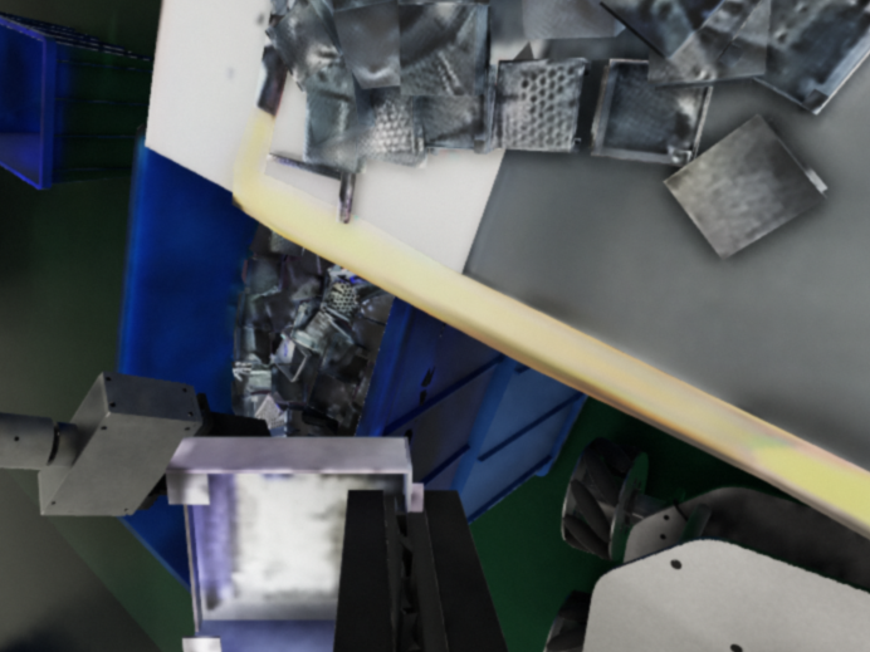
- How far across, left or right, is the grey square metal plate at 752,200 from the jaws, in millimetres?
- About 153 mm right.
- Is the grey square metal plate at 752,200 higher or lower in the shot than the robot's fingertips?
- In the shot, the grey square metal plate at 752,200 appears higher than the robot's fingertips.
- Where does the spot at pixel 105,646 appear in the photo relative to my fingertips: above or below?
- The spot at pixel 105,646 appears below the fingertips in the photo.
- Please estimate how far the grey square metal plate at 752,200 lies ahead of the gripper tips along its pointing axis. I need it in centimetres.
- 16.4 cm.
